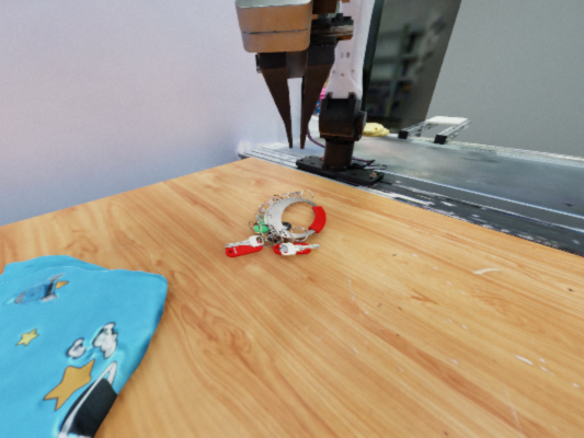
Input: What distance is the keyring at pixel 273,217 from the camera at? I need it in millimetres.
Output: 345 mm
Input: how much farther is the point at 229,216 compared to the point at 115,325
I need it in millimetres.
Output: 188 mm
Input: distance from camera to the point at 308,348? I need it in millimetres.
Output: 188 mm
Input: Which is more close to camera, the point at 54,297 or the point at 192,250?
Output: The point at 54,297
